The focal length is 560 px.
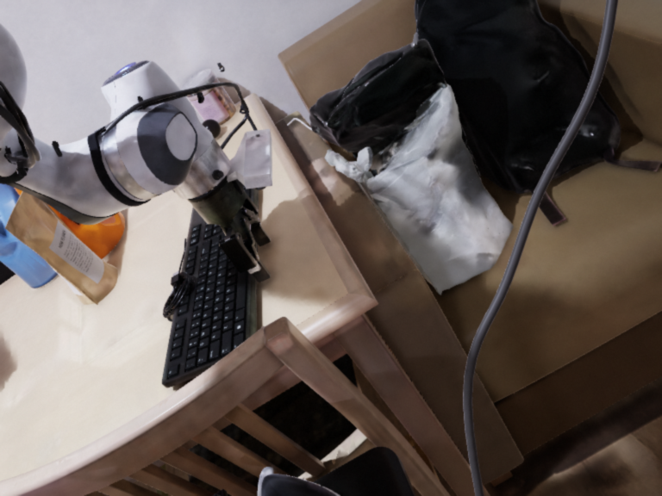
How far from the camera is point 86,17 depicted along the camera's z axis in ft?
4.214

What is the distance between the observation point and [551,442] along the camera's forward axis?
1.278 m

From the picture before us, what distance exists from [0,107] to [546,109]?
98.4 centimetres

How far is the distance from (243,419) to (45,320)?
63.6 centimetres

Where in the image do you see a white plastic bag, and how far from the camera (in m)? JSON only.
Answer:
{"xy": [452, 194], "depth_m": 1.047}

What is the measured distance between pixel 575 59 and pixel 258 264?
75.3 centimetres

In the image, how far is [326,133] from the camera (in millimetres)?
1213

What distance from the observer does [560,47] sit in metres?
1.105

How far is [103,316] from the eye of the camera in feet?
3.355

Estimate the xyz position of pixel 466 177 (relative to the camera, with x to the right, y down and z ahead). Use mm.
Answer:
(256, -133, 1064)

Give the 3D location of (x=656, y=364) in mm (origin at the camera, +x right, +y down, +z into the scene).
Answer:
(668, 240, 1158)

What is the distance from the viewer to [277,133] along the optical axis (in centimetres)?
123.2

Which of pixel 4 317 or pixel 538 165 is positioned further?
pixel 4 317

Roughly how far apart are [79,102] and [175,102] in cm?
81.1

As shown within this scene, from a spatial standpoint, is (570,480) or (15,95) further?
(570,480)

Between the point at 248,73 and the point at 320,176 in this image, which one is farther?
the point at 248,73

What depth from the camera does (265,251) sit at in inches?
36.42

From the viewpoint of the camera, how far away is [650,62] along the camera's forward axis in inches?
39.78

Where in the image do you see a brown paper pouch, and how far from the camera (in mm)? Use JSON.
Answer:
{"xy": [79, 265], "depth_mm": 1035}
